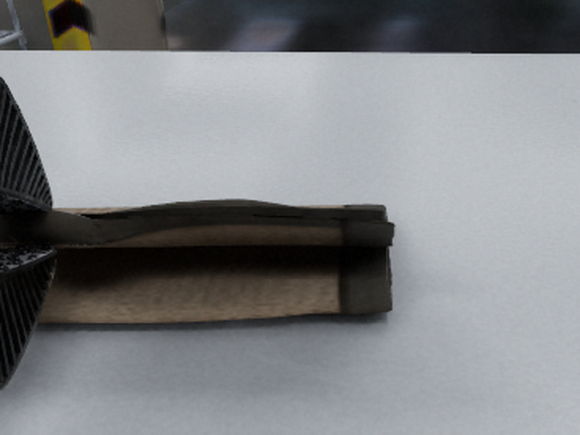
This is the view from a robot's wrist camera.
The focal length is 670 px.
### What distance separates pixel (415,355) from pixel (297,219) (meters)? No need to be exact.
0.06 m

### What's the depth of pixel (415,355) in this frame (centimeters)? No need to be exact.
20 cm

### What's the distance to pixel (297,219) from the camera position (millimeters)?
206 mm

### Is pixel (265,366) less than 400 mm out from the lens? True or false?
true

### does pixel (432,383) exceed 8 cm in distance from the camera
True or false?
true

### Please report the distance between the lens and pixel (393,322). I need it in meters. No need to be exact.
0.22 m

